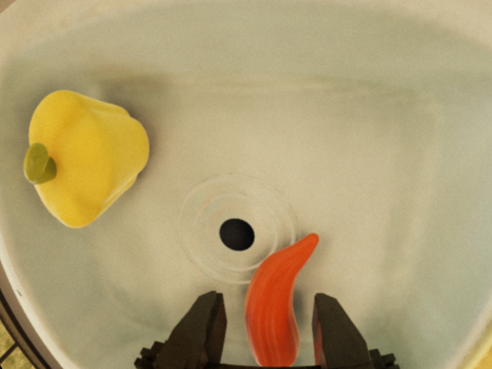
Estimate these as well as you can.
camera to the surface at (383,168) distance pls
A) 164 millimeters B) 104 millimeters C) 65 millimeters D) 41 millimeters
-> B)
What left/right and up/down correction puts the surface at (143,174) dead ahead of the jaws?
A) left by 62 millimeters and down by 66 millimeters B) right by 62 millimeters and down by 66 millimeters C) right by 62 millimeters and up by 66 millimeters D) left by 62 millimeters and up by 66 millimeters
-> D)
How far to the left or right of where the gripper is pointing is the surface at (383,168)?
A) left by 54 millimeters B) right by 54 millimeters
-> B)
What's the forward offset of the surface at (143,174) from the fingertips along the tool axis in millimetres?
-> 13 millimeters
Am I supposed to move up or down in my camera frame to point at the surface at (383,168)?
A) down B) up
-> B)
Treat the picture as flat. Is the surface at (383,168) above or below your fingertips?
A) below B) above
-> B)
